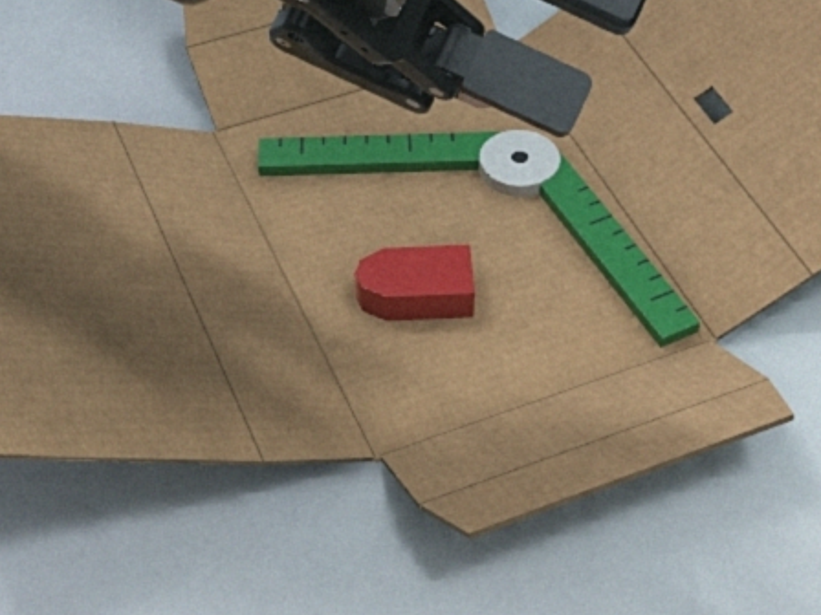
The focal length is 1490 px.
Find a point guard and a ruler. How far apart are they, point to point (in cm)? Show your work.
Point guard: at (442, 288), depth ≈ 62.3 cm
Ruler: at (600, 231), depth ≈ 65.5 cm
Gap in the image plane ≈ 7.5 cm
Depth gap = 65.5 - 62.3 = 3.2 cm
Straight-line distance = sqrt(gap in the image plane^2 + depth gap^2) = sqrt(7.5^2 + 3.2^2) = 8.2 cm
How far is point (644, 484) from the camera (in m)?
0.586
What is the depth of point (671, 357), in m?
0.618
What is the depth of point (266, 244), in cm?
66.1
